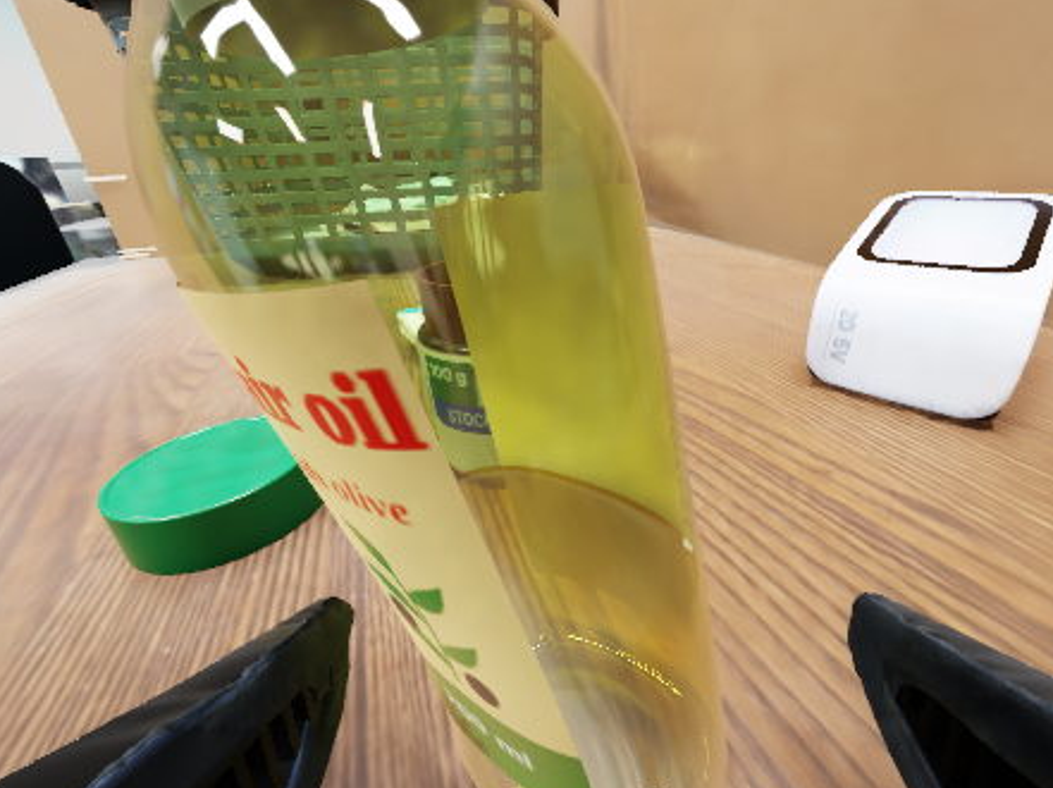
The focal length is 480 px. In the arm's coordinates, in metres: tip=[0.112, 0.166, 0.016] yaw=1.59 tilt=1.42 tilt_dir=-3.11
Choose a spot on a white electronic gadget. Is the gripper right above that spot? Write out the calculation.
White electronic gadget: pixel (930, 330)
Going straight down, the gripper lands at: (611, 726)
Gap right in the picture ≈ 0.152 m
Gap up in the picture ≈ 0.140 m
Picture right, in the arm's axes = (cos(yaw), sin(yaw)) = (cos(1.59), sin(1.59)) = (-0.019, 1.000)
Picture up, in the arm's axes = (-sin(yaw), cos(yaw)) = (-1.000, -0.019)
Move = gap right · picture right + gap up · picture up = 0.152 · (-0.019, 1.000) + 0.140 · (-1.000, -0.019) = (-0.143, 0.149) m
New position = tip + move = (0.112, 0.166) + (-0.143, 0.149) = (-0.031, 0.315) m
Distance to move = √((-0.143)² + 0.149²) = 0.207 m
Lined up (within 0.02 m)? 0.207 ≥ 0.02, so no
